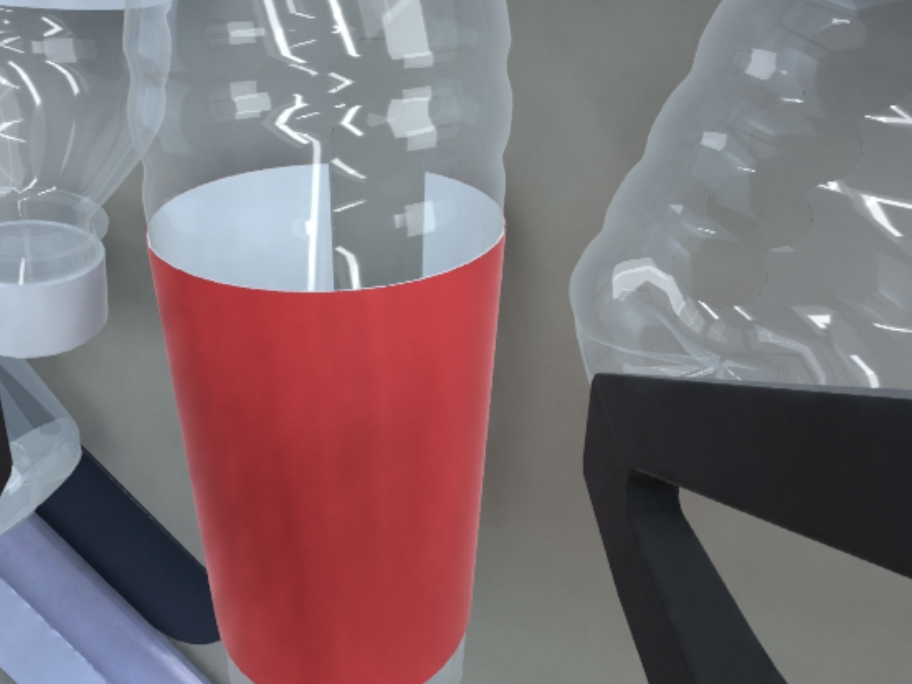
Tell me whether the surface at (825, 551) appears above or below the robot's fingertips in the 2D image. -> Below
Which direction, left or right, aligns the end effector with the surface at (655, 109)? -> Right
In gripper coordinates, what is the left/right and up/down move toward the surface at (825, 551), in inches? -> Right by 4.5in, down by 2.4in
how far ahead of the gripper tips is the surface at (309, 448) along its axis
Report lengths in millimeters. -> Approx. 17mm
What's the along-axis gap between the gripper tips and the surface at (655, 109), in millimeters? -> Approx. 52mm
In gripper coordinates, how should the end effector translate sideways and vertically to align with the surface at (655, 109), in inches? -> Right by 2.4in, up by 1.5in
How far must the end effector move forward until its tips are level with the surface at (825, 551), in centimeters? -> Approx. 5.3cm
